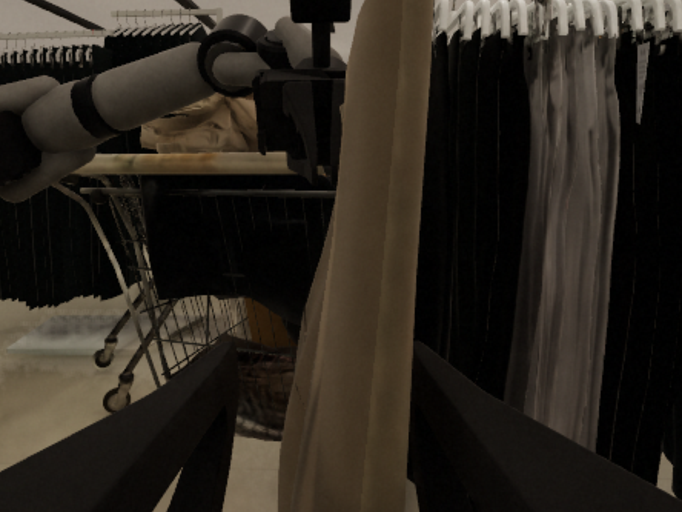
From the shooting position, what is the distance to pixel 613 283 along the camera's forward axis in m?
0.80

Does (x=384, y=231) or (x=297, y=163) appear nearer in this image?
(x=384, y=231)

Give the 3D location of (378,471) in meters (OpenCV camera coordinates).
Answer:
(0.005, 0.027, 0.070)

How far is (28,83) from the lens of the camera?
0.54 metres

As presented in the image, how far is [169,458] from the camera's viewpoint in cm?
7.6

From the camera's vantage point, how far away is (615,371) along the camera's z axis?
0.80 m

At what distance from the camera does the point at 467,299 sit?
79.8cm

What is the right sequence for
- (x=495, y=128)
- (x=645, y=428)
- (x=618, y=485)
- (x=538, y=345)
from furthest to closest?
(x=645, y=428)
(x=538, y=345)
(x=495, y=128)
(x=618, y=485)

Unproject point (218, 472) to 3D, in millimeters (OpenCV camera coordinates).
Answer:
(-24, 42, 104)

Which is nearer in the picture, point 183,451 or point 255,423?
point 183,451

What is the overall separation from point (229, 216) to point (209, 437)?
2.448 ft

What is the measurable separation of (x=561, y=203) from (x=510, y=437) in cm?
74.4

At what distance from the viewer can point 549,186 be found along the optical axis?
74.8 cm

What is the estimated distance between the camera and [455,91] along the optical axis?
731 millimetres

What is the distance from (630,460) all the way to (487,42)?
26.42 inches

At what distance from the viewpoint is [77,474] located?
0.06 metres

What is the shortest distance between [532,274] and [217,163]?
0.48 m
